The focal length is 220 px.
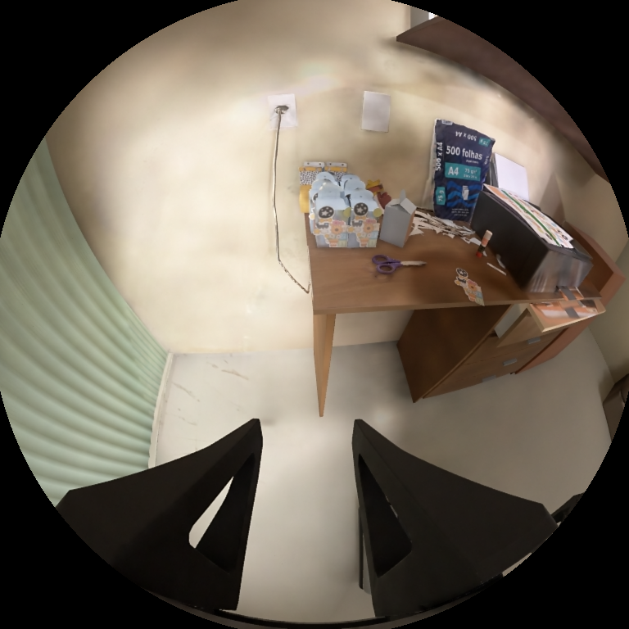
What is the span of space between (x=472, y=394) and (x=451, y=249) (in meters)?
1.11

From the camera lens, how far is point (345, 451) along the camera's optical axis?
3.174ft

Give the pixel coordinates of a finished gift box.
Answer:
(328,219)

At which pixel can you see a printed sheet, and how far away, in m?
(538, 215), 0.411 m

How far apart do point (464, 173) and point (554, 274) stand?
439mm

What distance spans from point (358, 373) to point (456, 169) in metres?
1.12

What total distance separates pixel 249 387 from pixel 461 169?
1419 millimetres

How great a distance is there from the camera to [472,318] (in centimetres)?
64.5

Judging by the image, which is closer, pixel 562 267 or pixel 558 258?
pixel 558 258

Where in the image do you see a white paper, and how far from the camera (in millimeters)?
(515, 181), 489 millimeters

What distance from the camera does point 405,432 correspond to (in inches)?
39.79

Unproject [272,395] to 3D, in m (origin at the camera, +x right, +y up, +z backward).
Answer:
(-0.234, -0.447, -1.166)

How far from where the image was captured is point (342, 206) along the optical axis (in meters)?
0.42

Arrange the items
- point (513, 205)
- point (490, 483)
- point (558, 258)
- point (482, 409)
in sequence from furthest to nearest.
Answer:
point (482, 409)
point (490, 483)
point (513, 205)
point (558, 258)

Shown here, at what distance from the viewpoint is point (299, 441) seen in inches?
39.51

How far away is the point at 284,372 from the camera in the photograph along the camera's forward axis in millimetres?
1256

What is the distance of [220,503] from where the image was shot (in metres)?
0.76

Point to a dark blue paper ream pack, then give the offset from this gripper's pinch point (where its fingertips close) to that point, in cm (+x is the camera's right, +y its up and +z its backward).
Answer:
[451, 179], offset (46.1, 49.8, -46.7)

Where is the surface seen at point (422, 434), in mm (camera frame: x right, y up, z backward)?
(586, -653, -994)

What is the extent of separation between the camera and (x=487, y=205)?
0.48 meters

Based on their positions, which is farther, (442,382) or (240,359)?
(240,359)
